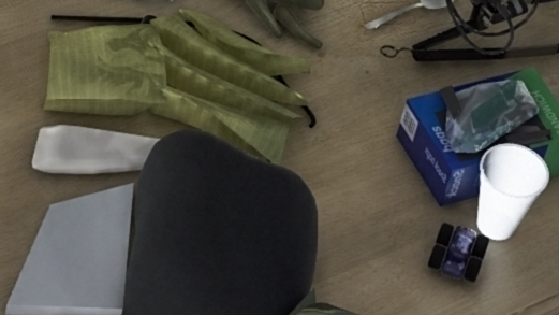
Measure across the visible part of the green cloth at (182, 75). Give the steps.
True size ≈ 33.7 cm
Edges: (50, 43), (307, 105)
Size in the image = sqrt((307 - 50)^2 + (105 - 43)^2) = 264 px
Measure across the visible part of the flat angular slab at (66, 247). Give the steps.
True size ≈ 11.4 cm
Edges: (32, 245), (127, 253)
Size in the image = sqrt((127 - 32)^2 + (253 - 245)^2) = 95 px
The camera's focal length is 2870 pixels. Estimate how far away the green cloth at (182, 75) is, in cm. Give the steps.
Depth = focal length * true size / size in the image = 2870 * 33.7 / 264 = 366.4 cm
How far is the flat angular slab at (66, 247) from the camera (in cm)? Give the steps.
Depth = focal length * true size / size in the image = 2870 * 11.4 / 95 = 344.4 cm
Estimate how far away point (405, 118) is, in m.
3.698
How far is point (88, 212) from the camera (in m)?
3.501
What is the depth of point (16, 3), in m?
3.734
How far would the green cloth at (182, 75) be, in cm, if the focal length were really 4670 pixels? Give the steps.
Depth = focal length * true size / size in the image = 4670 * 33.7 / 264 = 596.1 cm
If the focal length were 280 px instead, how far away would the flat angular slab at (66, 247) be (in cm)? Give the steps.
Depth = focal length * true size / size in the image = 280 * 11.4 / 95 = 33.6 cm
